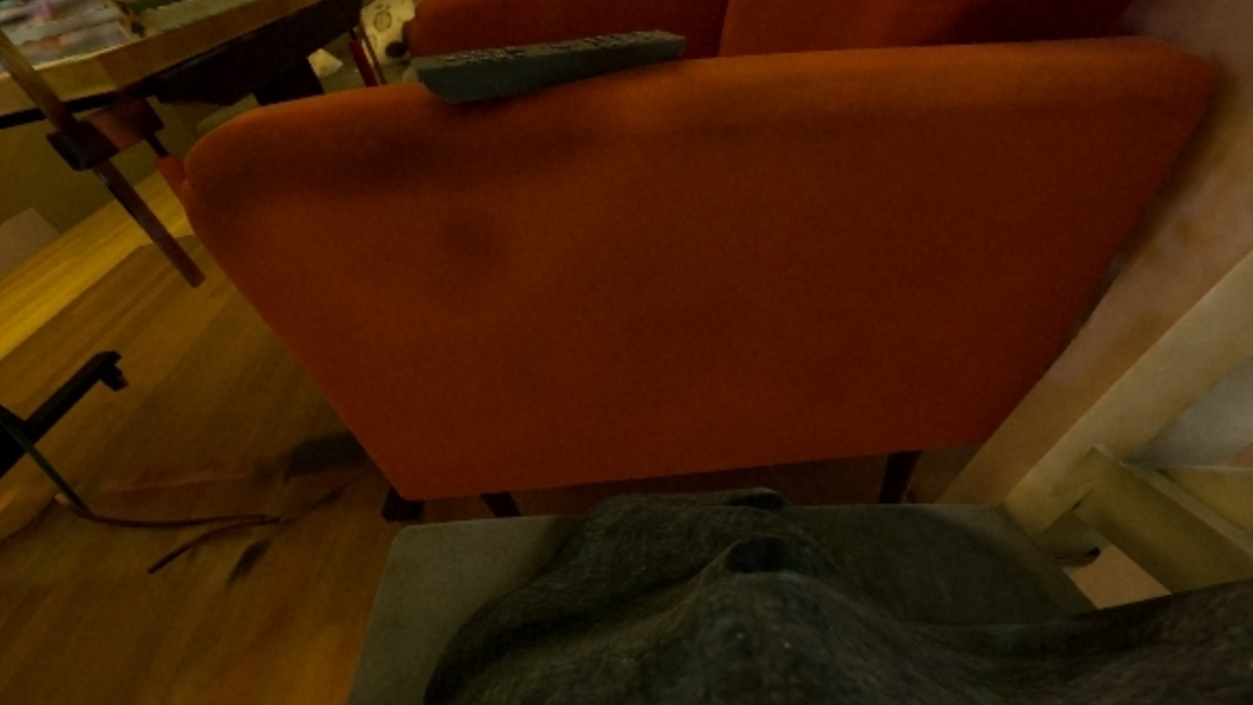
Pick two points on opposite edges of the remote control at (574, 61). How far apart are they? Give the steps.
Physical size ~ 17.3 cm
Opposite edges: (421, 82), (685, 46)
Size in the image = sqrt((685 - 421)**2 + (82 - 46)**2) = 266 px
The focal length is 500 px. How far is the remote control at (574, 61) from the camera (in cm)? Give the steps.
Depth = focal length * physical size / size in the image = 500 * 17.3 / 266 = 32.5 cm
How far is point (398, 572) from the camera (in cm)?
29.2
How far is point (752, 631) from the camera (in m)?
0.11
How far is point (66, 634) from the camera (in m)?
0.94
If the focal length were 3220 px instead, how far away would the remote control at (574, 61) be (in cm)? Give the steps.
Depth = focal length * physical size / size in the image = 3220 * 17.3 / 266 = 209.4 cm
